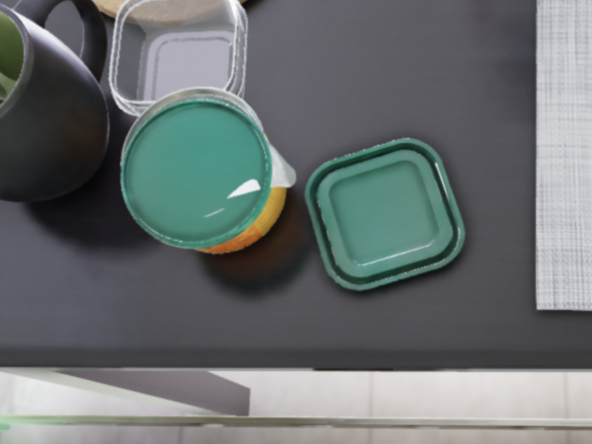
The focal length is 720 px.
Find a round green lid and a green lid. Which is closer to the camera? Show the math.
Round green lid: at (172, 151), depth ≈ 41.5 cm
Green lid: at (409, 230), depth ≈ 45.6 cm
Comparison: 41.5 < 45.6
Answer: round green lid
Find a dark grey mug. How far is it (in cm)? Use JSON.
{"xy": [51, 107], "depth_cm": 40.5}
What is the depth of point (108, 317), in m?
0.464
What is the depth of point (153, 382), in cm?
80.5
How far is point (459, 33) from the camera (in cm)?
49.4
